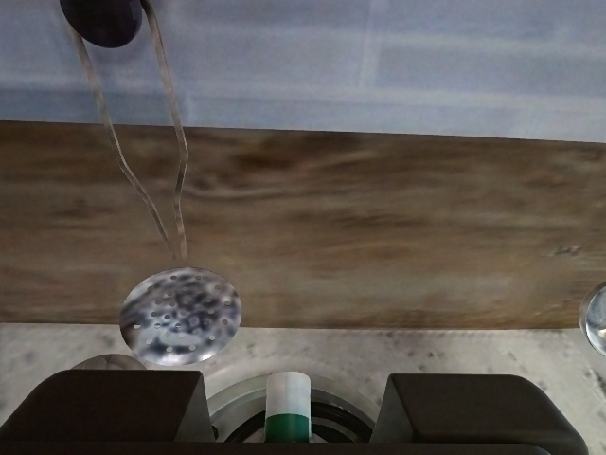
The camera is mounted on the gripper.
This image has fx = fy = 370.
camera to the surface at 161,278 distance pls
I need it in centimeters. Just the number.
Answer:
15.2
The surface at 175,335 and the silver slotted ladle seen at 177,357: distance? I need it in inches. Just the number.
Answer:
0.4
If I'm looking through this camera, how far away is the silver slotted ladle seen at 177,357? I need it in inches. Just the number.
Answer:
6.6
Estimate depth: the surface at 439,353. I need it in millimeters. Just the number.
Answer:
230
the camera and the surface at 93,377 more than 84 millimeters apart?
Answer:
No.
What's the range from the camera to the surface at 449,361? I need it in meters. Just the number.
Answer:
0.226
